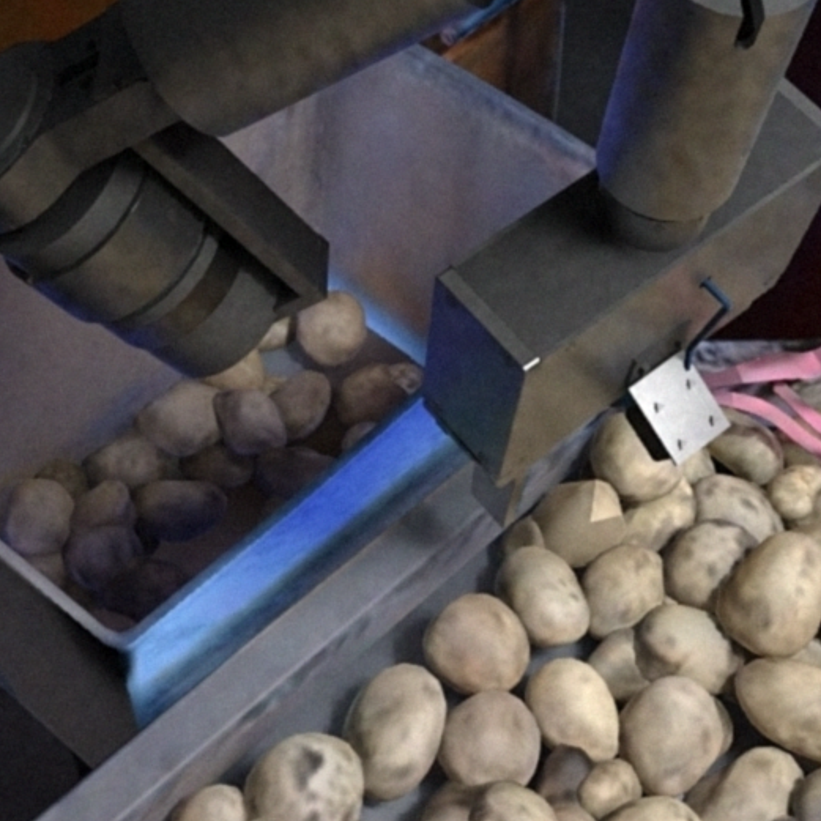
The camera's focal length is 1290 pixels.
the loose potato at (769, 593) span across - 0.06 meters
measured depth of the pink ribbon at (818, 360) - 0.69 meters
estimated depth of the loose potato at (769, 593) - 0.59 meters
